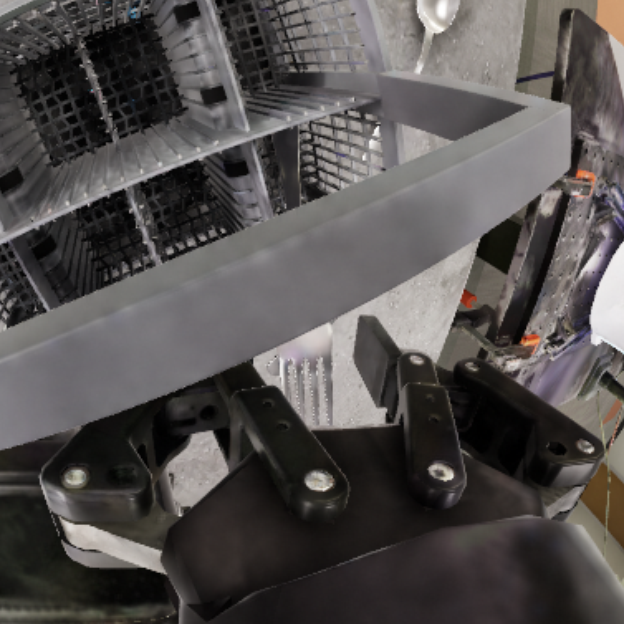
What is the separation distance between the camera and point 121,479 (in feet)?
0.26

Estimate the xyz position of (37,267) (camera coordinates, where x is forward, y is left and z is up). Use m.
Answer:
(0.147, 0.112, 0.017)

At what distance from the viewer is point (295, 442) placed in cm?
8.6

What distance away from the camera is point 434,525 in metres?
0.07

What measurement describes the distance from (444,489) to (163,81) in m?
0.24

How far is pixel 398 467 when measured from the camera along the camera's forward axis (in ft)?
0.30

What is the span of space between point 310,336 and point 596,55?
484mm

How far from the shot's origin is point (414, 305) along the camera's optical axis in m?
0.40

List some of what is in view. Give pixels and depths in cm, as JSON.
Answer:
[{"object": "dark grey cutlery basket", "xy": [391, 219], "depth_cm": 6.1}, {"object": "silver fork", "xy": [316, 341], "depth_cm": 16.6}]

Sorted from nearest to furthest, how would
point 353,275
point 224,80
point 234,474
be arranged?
point 353,275 → point 234,474 → point 224,80

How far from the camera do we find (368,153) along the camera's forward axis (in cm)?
19.1

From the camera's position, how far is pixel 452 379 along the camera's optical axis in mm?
135

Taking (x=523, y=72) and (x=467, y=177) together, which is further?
(x=523, y=72)

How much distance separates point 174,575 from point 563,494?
92mm

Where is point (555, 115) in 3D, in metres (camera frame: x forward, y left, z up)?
(0.077, -0.056, 0.041)

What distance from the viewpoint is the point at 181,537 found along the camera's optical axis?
0.07 metres

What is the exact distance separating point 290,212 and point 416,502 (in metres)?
0.06

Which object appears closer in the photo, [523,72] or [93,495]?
[93,495]
